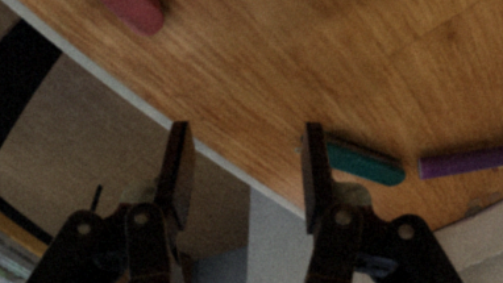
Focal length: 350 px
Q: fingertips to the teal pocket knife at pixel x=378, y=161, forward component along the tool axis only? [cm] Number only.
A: 5.6
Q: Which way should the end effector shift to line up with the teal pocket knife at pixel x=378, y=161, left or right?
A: right
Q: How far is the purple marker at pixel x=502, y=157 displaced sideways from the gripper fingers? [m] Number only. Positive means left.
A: -0.194
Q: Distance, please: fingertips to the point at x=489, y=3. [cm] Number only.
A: 15.5
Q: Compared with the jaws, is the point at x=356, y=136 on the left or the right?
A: right
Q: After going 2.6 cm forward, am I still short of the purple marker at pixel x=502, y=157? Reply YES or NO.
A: YES
